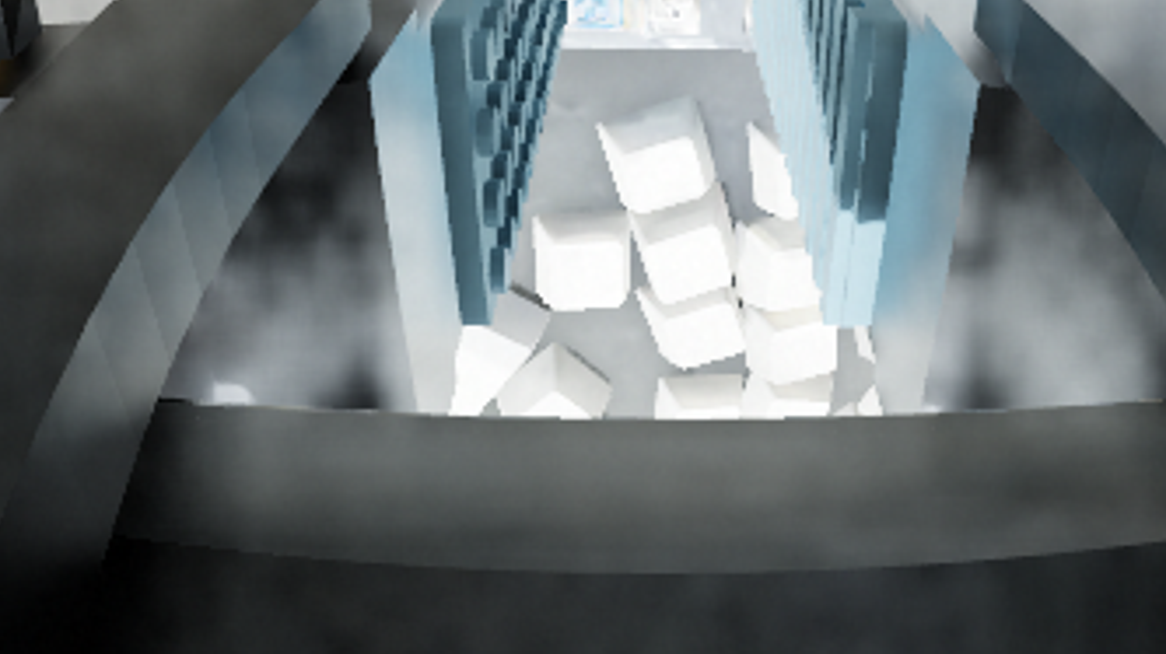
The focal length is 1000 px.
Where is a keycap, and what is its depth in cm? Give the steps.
Position in the image: (639, 145)
Edges: (645, 109), (673, 202)
Size in the image = √((673 - 645)² + (202 - 109)²) = 97 px
True size ≈ 1.7 cm
Distance from the camera = focal length · true size / size in the image = 1000 · 1.7 / 97 = 17.5 cm
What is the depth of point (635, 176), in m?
0.177
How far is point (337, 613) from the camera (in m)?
0.019
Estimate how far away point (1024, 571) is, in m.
0.020
